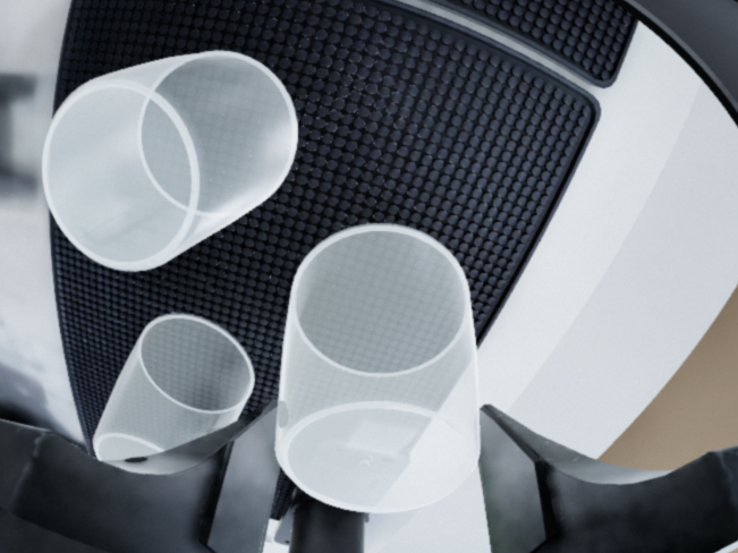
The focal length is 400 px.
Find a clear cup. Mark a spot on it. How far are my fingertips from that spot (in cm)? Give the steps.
Where the fingertips would meet: at (380, 401), depth ≈ 14.3 cm
Clear cup: at (346, 339), depth ≈ 12.2 cm
Forward = object depth − fingertip depth = 12.2 − 14.3 = -2.1 cm
Right of the fingertips ≈ -1.2 cm
Down from the fingertips ≈ -2.4 cm
Straight-line distance = √(forward² + right² + down²) = √((-2.1)² + (-1.2)² + (-2.4)²) = 3.4 cm
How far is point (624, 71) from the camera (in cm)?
15.5
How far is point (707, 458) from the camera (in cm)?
3.4
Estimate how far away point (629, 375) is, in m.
1.31
